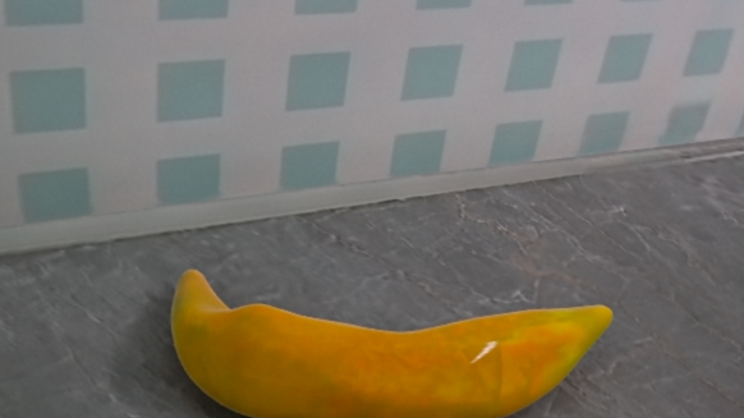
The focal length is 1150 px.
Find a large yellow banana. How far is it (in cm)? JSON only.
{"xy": [224, 343], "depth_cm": 39.8}
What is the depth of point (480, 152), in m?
0.627
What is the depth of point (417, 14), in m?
0.551
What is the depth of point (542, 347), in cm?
43.2
